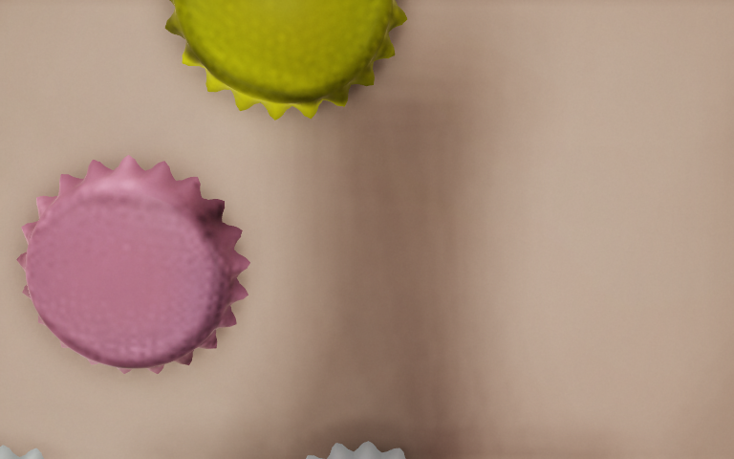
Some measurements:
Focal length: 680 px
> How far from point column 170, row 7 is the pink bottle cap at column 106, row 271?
3.5 cm.
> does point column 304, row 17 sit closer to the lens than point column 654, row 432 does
Yes.
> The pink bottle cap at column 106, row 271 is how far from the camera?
8.9 cm.
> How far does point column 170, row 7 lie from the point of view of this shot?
8.7 cm.
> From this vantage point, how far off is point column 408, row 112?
9.2 cm.
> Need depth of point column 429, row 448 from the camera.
10.4 cm.
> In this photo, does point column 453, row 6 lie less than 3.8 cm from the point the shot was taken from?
No.
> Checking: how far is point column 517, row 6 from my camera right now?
8.9 cm.
